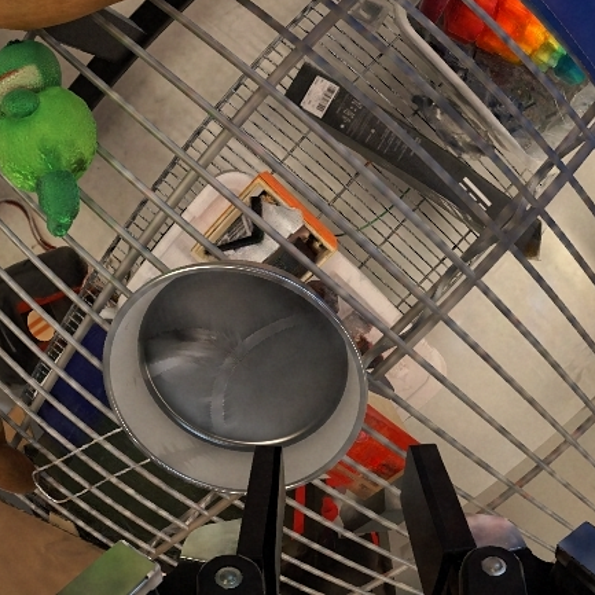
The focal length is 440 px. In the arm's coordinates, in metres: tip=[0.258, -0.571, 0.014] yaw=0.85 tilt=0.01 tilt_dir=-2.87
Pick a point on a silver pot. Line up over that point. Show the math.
Silver pot: pixel (267, 341)
Going straight down, the gripper lands at: (337, 358)
Gap right in the image: about -0.029 m
Gap up in the image: about 0.008 m
Image right, in the arm's axes = (cos(yaw), sin(yaw)) = (cos(0.85), sin(0.85)) = (0.660, 0.751)
Image up, in the arm's axes = (-sin(yaw), cos(yaw)) = (-0.751, 0.660)
Move = gap right * image right + gap up * image up = -0.029 * (0.660, 0.751) + 0.008 * (-0.751, 0.660) = (-0.025, -0.016) m
New position = tip + move = (0.258, -0.571) + (-0.025, -0.016) = (0.233, -0.587) m
Distance to move = sqrt((-0.025)^2 + (-0.016)^2) = 0.030 m
Lined up before the move (within 0.02 m)? 0.030 >= 0.02, so no
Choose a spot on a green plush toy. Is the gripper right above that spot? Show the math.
Green plush toy: pixel (59, 135)
Going straight down, the gripper lands at: (337, 358)
Gap right in the image: about -0.097 m
Gap up in the image: about 0.092 m
Image right, in the arm's axes = (cos(yaw), sin(yaw)) = (cos(0.85), sin(0.85)) = (0.660, 0.751)
Image up, in the arm's axes = (-sin(yaw), cos(yaw)) = (-0.751, 0.660)
Move = gap right * image right + gap up * image up = -0.097 * (0.660, 0.751) + 0.092 * (-0.751, 0.660) = (-0.133, -0.012) m
New position = tip + move = (0.258, -0.571) + (-0.133, -0.012) = (0.125, -0.583) m
Distance to move = sqrt((-0.133)^2 + (-0.012)^2) = 0.134 m
Lined up (within 0.02 m)? 0.134 >= 0.02, so no
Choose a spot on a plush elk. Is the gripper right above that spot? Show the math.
Plush elk: pixel (11, 470)
Going straight down, the gripper lands at: (337, 358)
Gap right in the image: about -0.165 m
Gap up in the image: about -0.064 m
Image right, in the arm's axes = (cos(yaw), sin(yaw)) = (cos(0.85), sin(0.85)) = (0.660, 0.751)
Image up, in the arm's axes = (-sin(yaw), cos(yaw)) = (-0.751, 0.660)
Move = gap right * image right + gap up * image up = -0.165 * (0.660, 0.751) + (-0.064) * (-0.751, 0.660) = (-0.061, -0.166) m
New position = tip + move = (0.258, -0.571) + (-0.061, -0.166) = (0.197, -0.737) m
Distance to move = sqrt((-0.061)^2 + (-0.166)^2) = 0.177 m
Lined up (within 0.02 m)? 0.177 >= 0.02, so no
